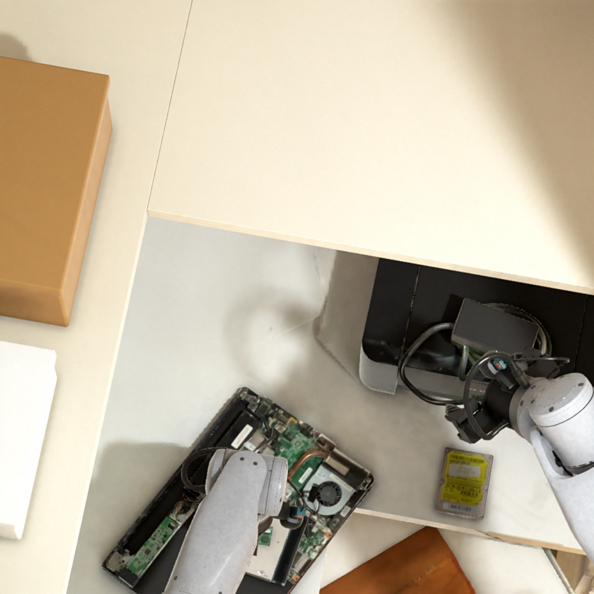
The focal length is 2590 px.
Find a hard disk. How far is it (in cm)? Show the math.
Pixel: (473, 480)
Opposite edges: (459, 516), (469, 451)
Size in the image = sqrt((469 - 459)^2 + (516 - 451)^2) = 66 px
Real size ≈ 9.6 cm
Distance = focal length * real size / size in the image = 2590 * 9.6 / 66 = 376.7 cm
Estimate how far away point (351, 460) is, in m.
3.672
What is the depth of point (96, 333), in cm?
304.9
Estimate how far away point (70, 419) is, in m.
3.014
